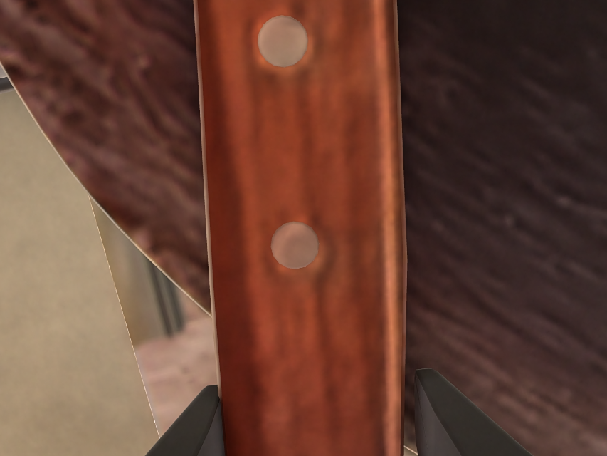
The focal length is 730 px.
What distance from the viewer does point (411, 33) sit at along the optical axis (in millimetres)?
123

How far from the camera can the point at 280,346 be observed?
101 mm

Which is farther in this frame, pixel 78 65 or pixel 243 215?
pixel 78 65

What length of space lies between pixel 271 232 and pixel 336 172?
0.039ft

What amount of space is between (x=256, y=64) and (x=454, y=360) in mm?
65

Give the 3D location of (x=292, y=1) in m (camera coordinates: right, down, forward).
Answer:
(-0.001, -0.029, 0.094)

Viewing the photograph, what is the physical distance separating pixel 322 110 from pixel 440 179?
3.7cm

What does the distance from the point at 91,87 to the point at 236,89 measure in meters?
0.037

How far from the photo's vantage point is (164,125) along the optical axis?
12.3cm

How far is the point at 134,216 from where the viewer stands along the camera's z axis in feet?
0.409

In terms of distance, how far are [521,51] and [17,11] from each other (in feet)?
0.275

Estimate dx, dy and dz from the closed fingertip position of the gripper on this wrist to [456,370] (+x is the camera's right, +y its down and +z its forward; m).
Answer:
(0.024, -0.003, 0.015)

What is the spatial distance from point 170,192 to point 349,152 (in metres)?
0.040

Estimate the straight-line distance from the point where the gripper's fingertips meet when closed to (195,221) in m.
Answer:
0.038

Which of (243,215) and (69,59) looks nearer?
(243,215)

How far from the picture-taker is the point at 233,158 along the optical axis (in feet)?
0.319

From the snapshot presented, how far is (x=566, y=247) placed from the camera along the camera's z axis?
0.420 ft

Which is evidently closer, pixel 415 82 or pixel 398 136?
pixel 398 136

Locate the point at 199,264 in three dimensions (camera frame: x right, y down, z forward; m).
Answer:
(-0.018, 0.006, 0.126)

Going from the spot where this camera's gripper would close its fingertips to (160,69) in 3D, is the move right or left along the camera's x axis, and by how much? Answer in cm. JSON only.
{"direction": "left", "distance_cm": 2.7}

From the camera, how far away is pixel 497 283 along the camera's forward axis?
12.8 cm

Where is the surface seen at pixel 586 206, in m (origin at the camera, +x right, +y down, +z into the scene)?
(0.049, -0.004, 0.127)

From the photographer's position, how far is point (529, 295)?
0.129m

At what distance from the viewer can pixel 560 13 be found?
0.123m
